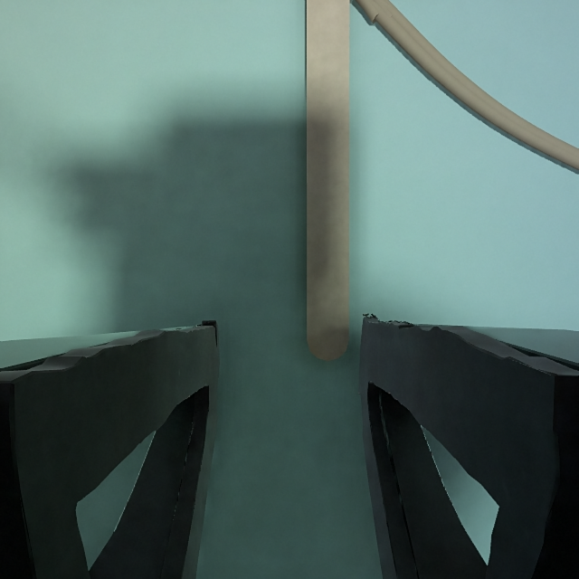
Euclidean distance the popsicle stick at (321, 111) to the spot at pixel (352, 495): 8.9 centimeters
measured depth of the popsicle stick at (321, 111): 11.3 centimeters
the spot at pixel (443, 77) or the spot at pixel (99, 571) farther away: The spot at pixel (443, 77)
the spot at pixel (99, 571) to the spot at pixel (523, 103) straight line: 12.1 centimeters
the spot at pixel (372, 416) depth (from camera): 8.2 centimeters
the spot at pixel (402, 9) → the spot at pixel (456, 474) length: 10.8 centimeters
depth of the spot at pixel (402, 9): 11.4 centimeters
